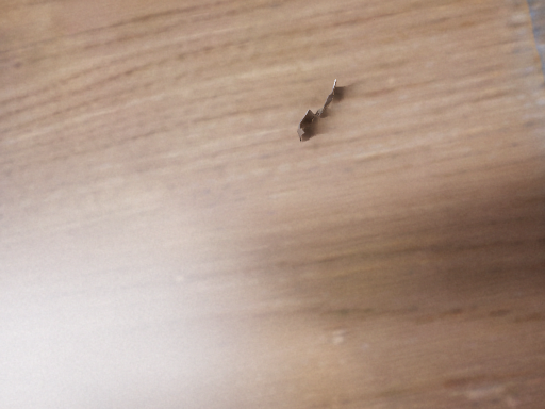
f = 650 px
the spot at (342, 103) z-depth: 0.257 metres.
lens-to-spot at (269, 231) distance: 0.252 metres.
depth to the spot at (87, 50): 0.258 metres.
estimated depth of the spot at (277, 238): 0.252 metres.
